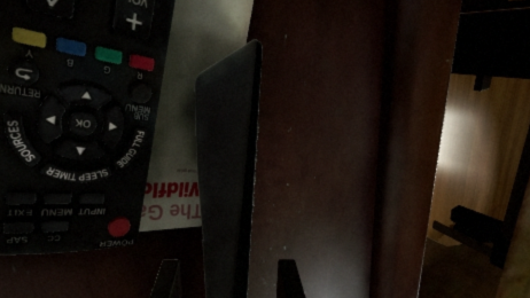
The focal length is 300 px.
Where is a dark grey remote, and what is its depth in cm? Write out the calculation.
Location: (219, 158)
Endpoints: (198, 196), (253, 199)
Apparent span = sqrt((253 - 198)^2 + (199 - 196)^2) = 55 px
Actual span: about 2.4 cm
Depth = focal length * actual span / apparent span = 300 * 2.4 / 55 = 13.1 cm
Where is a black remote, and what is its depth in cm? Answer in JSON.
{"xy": [47, 80], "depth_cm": 9.4}
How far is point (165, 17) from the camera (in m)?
0.10
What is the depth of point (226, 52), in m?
0.14
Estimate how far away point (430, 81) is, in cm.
19.7
